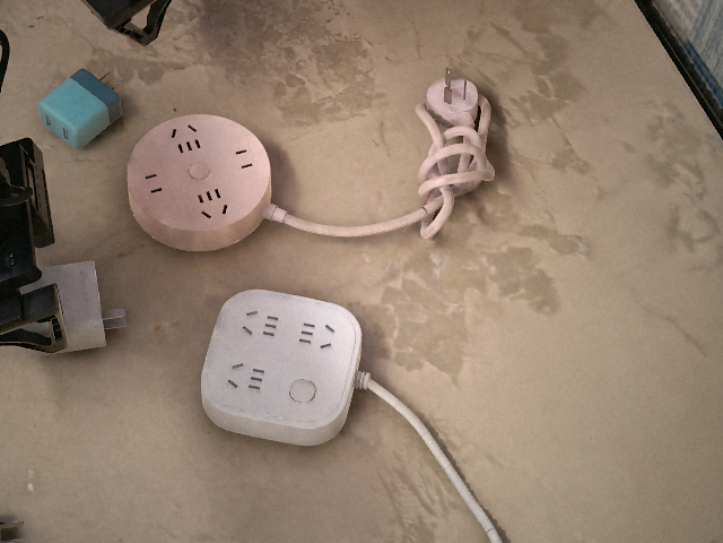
Checking: how far is the spot at <712, 218> from the blue plug at <85, 110> in m? Roughly is fine.
Answer: 0.5
What distance separates the pink round power strip at <201, 163> from the camera in m? Roughly is fine.
Answer: 1.3
How far away from the viewer does the blue plug at <85, 110> sit in m? Roughly is fine.
Answer: 1.4
